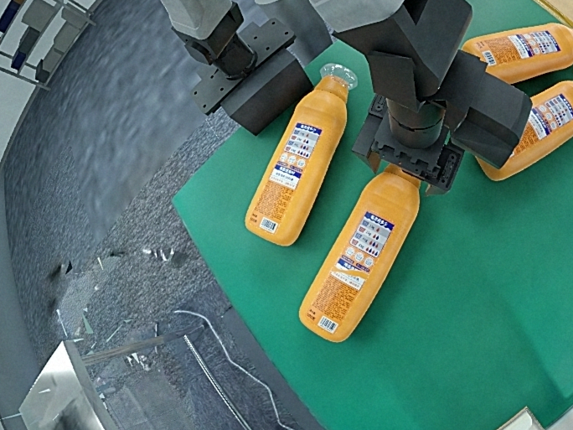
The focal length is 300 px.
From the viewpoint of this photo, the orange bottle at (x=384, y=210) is 371 mm away.
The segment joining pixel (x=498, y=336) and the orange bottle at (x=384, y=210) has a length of 272 mm.
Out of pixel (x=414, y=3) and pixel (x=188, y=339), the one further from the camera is pixel (x=188, y=339).
